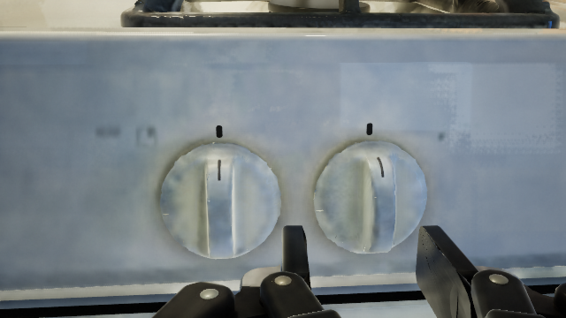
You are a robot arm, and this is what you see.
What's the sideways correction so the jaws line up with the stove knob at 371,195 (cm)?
Right: 1.4 cm.
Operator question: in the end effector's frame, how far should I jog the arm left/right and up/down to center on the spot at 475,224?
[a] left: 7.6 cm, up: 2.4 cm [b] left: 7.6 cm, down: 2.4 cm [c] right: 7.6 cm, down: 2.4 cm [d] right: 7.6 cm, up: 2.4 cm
[c] right: 7.6 cm, down: 2.4 cm
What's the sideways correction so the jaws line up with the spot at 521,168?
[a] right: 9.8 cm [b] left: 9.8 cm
[a] right: 9.8 cm
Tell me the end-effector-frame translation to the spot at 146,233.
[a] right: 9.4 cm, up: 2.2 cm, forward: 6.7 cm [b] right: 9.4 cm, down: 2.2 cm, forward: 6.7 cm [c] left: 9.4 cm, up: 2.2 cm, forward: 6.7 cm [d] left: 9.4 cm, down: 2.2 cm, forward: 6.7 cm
[d] left: 9.4 cm, down: 2.2 cm, forward: 6.7 cm
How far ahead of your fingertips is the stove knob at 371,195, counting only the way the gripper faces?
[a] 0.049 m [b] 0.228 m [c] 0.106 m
[a] 0.049 m
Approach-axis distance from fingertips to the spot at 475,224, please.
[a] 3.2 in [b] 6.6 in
[a] 3.2 in
